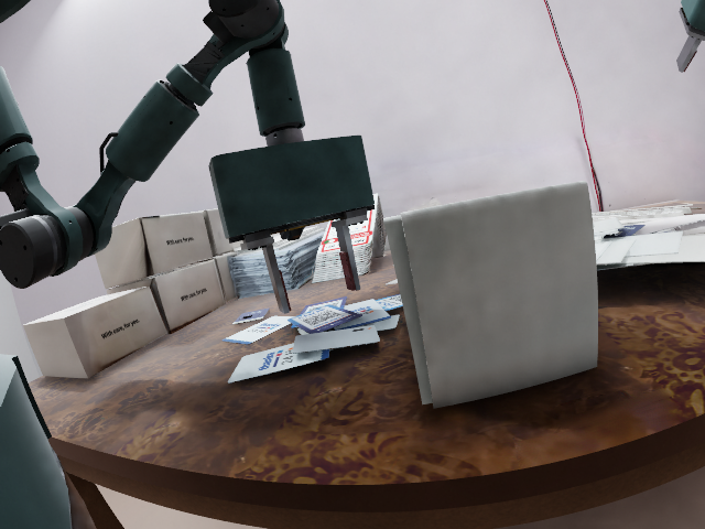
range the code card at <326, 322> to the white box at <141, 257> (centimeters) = 31.5
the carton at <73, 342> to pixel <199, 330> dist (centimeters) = 18.8
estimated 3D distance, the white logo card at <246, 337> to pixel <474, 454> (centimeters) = 30.2
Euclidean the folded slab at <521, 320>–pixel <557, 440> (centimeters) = 6.4
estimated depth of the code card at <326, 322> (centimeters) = 35.3
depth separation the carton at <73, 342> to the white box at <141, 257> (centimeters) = 15.0
